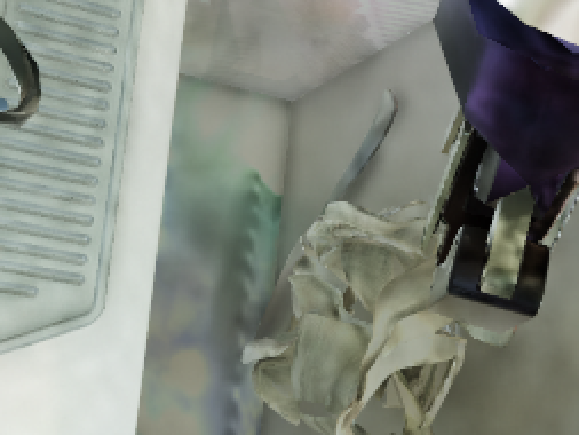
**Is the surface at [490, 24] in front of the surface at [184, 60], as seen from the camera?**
Yes.

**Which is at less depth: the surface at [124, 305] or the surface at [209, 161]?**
The closer one is the surface at [124, 305].

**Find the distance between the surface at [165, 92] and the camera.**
That's 15.6 inches.

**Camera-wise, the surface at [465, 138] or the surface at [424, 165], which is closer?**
I'd say the surface at [465, 138].

